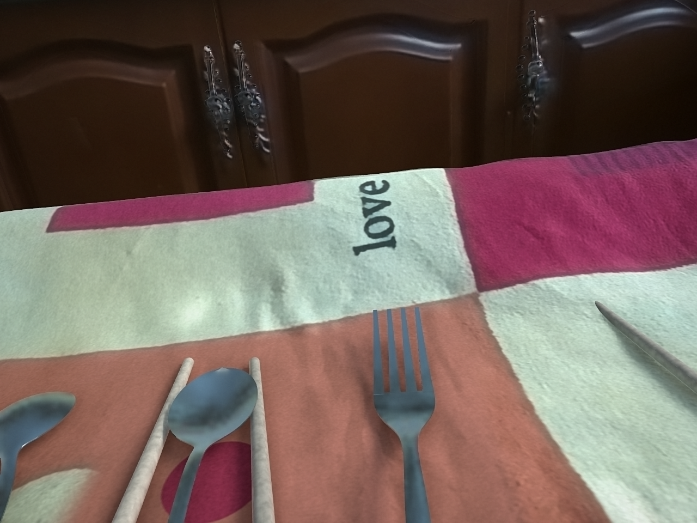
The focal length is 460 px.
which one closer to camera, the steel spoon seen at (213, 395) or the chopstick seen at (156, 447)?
the chopstick

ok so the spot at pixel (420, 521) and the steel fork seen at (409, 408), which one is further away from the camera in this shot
the steel fork seen at (409, 408)

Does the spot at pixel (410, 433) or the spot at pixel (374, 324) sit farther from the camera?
the spot at pixel (374, 324)

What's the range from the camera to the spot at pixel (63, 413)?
18.6 centimetres

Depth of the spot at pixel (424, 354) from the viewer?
20.0 centimetres

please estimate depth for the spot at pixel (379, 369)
19.6 centimetres

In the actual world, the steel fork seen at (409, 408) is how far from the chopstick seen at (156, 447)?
9.3 centimetres

